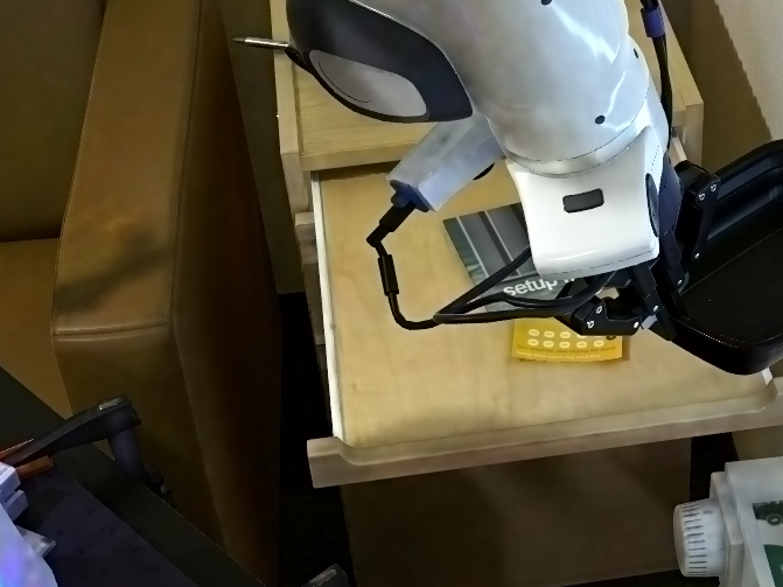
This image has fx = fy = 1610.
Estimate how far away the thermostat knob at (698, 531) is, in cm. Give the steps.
True span ≈ 6.1 cm
Edge pixels: (695, 501), (703, 576)
Span in pixels = √((703 − 695)² + (576 − 501)²) = 75 px
Depth = focal length × true span ÷ span in pixels = 1610 × 6.1 ÷ 75 = 130.9 cm
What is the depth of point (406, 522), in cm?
179.9
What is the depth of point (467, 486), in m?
1.776
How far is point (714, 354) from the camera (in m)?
1.016
